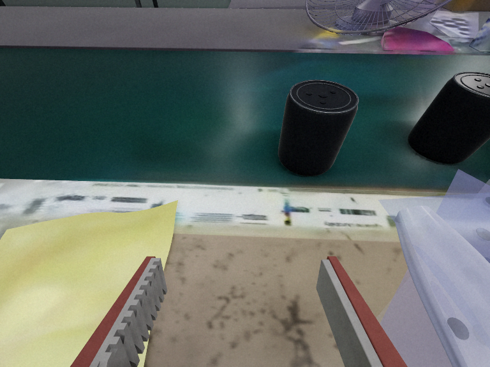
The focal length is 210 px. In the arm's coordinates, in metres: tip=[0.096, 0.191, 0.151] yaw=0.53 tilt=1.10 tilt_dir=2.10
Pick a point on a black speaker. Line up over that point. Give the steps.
Black speaker: pixel (334, 112)
Where the gripper would land: (242, 306)
Gap right in the image ≈ 0.081 m
Gap up in the image ≈ 0.136 m
Image right, in the arm's axes = (cos(yaw), sin(yaw)) = (cos(0.53), sin(0.53)) = (0.863, 0.506)
Image up, in the arm's axes = (-sin(yaw), cos(yaw)) = (-0.506, 0.863)
Move = gap right · image right + gap up · image up = 0.081 · (0.863, 0.506) + 0.136 · (-0.506, 0.863) = (0.001, 0.158) m
Goal = tip + move = (0.096, 0.191) + (0.001, 0.158) = (0.097, 0.349) m
Distance to move = √(0.001² + 0.158²) = 0.158 m
Already lined up (within 0.02 m)? 0.158 ≥ 0.02, so no
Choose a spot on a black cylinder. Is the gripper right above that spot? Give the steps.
Black cylinder: pixel (450, 116)
Where the gripper would land: (242, 306)
Gap right in the image ≈ 0.228 m
Gap up in the image ≈ 0.173 m
Image right, in the arm's axes = (cos(yaw), sin(yaw)) = (cos(0.53), sin(0.53)) = (0.863, 0.506)
Image up, in the arm's axes = (-sin(yaw), cos(yaw)) = (-0.506, 0.863)
Move = gap right · image right + gap up · image up = 0.228 · (0.863, 0.506) + 0.173 · (-0.506, 0.863) = (0.109, 0.265) m
Goal = tip + move = (0.096, 0.191) + (0.109, 0.265) = (0.205, 0.456) m
Distance to move = √(0.109² + 0.265²) = 0.287 m
Lined up (within 0.02 m)? 0.287 ≥ 0.02, so no
